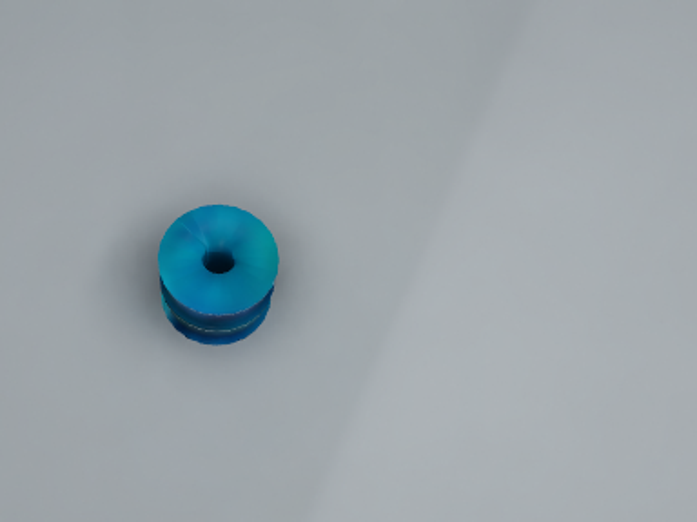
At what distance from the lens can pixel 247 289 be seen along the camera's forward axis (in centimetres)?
14.4

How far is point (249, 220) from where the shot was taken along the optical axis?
14.9 centimetres

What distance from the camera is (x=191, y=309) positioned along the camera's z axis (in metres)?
0.141

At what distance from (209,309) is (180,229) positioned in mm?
15

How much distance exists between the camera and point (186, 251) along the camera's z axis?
0.145 meters

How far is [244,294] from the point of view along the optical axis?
0.143 metres

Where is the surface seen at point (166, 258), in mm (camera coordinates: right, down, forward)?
(-31, 0, 144)

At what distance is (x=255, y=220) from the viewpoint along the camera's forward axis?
0.149 m

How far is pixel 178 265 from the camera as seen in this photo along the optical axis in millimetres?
144

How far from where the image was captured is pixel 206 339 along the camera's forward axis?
0.155 meters

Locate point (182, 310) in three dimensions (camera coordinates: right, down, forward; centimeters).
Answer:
(-2.9, 0.9, 14.8)

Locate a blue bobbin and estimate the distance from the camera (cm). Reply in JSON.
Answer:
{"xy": [215, 280], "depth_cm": 14.4}
